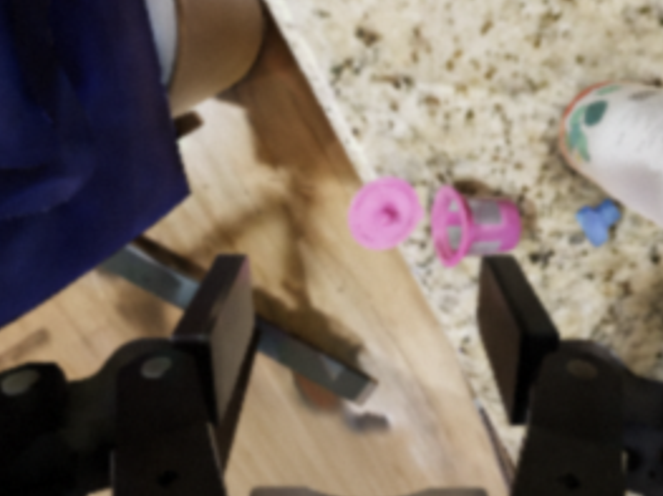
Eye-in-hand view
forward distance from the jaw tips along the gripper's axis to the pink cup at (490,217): 19.2 centimetres
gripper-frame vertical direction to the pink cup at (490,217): down
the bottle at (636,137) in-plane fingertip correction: right by 13.1 centimetres, then up by 0.1 centimetres
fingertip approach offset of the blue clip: 22.1 centimetres
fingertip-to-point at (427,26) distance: 24.2 centimetres
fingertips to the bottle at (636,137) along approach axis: 13.9 centimetres
